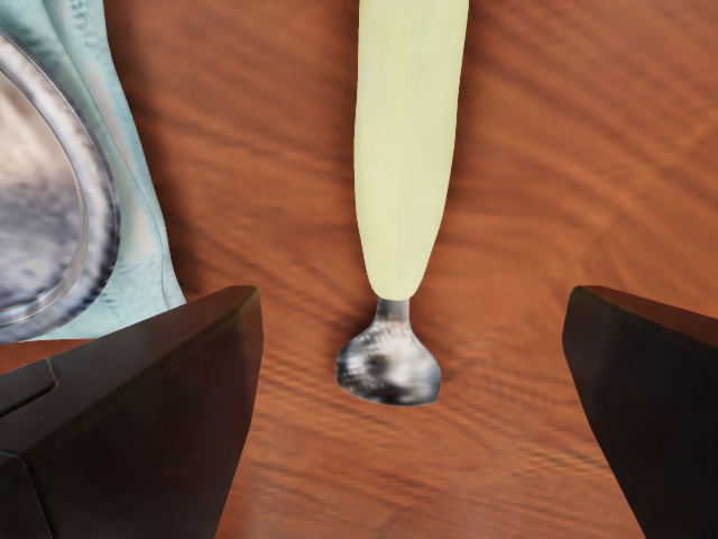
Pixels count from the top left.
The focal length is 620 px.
real distance pixel column 130, row 172 to the yellow-green handled scoop at pixel column 402, row 201 - 61 mm
real distance pixel column 385, row 173 to pixel column 384, row 238 - 18 mm
real distance pixel column 186, row 81 to pixel column 467, row 311 - 96 mm
real distance pixel column 29, row 32 to pixel column 626, row 465 - 123 mm
pixel column 626, row 465/pixel column 186, row 81 closer to camera - pixel column 626, row 465
farthest of pixel column 467, row 311 and pixel column 29, row 32 - pixel column 467, row 311
camera-to-yellow-green handled scoop at pixel column 402, row 201 distance - 133 mm
pixel column 384, row 238 observed depth - 141 mm
